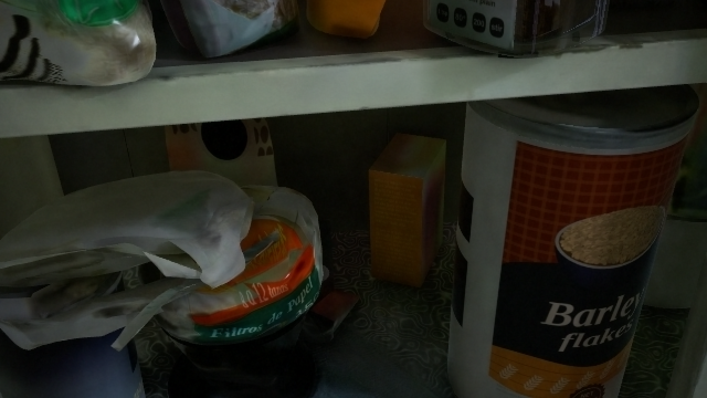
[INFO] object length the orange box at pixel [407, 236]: 13.9 cm
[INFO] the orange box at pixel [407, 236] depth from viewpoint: 60.3 cm
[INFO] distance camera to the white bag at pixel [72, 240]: 40.1 cm
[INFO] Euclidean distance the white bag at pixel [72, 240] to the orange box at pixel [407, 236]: 29.3 cm
